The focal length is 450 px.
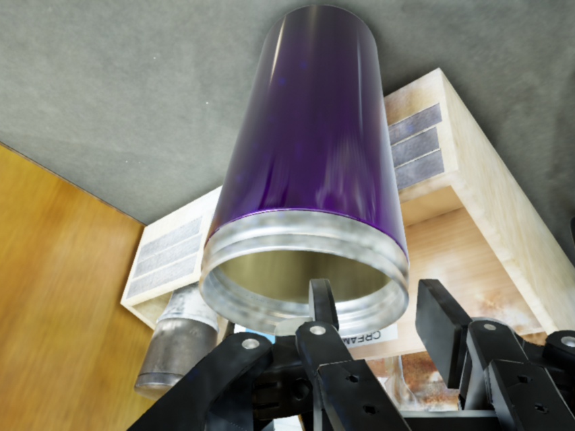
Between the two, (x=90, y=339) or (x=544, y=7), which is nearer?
(x=544, y=7)

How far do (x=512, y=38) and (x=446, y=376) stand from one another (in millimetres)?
201

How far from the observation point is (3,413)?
299 millimetres

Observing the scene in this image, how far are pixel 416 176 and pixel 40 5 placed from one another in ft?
0.77

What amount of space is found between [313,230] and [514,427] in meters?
0.08

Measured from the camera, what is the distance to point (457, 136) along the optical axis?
0.777 ft

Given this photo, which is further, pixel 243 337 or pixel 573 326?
pixel 573 326

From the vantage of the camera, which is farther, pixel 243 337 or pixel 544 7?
pixel 544 7

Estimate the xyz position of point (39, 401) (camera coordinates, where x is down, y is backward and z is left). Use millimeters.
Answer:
(133, -318, 177)

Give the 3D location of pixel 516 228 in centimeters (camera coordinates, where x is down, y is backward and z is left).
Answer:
(0.8, -27.4, -13.8)

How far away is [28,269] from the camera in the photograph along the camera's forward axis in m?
0.34

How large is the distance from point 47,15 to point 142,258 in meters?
0.21

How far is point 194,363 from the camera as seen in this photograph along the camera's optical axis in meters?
0.33

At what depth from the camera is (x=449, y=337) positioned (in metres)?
0.14

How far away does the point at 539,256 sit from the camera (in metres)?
0.30

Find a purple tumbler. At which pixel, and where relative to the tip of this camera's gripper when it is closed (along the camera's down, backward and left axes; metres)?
[326,151], offset (-0.057, 0.001, 0.017)

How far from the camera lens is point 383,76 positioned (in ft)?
0.91

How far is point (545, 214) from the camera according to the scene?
1.228 feet
